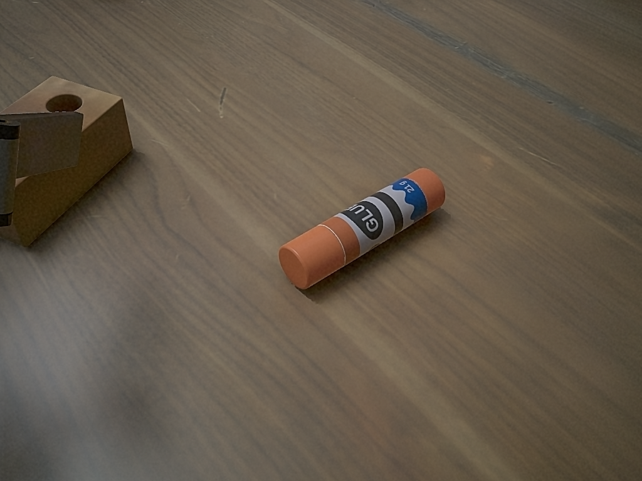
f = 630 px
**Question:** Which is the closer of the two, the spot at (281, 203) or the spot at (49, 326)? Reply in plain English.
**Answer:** Of the spot at (281, 203) and the spot at (49, 326), nearest the camera position is the spot at (49, 326).

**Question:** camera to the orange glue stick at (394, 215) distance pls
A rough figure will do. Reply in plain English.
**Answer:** In this image, the depth of the orange glue stick at (394, 215) is roughly 35 cm.

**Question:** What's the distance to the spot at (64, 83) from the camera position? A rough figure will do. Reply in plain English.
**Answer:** The spot at (64, 83) has a depth from the camera of 39 cm.

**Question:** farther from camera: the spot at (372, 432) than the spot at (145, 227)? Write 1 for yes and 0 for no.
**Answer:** 0

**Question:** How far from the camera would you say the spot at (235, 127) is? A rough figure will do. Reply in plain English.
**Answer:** The distance from the camera to the spot at (235, 127) is 43 cm.

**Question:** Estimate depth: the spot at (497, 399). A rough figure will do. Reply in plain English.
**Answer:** The spot at (497, 399) lies at roughly 30 cm from the camera.

